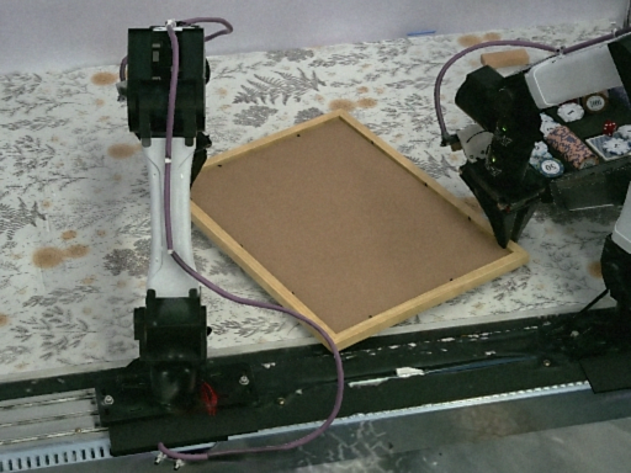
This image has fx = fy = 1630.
Depth estimate for the brown backing board located at [348, 261], please. Approximately 224 cm
How far away from the viewer does the light brown block located at [486, 59] sit? Approximately 265 cm
The loose poker chip located at [616, 147] is how far from the camera? Approximately 241 cm
Say the depth of point [366, 421]. Approximately 202 cm
So how far away from us is point [189, 12] in this picture? Approximately 263 cm
What depth would a depth sensor at the camera report for point [21, 404]? Approximately 204 cm
From the camera's point of view, how much farther is point [276, 48] than point [169, 248]? Approximately 76 cm
Is point [383, 81] out past 500 cm from the camera? Reply YES or NO. NO
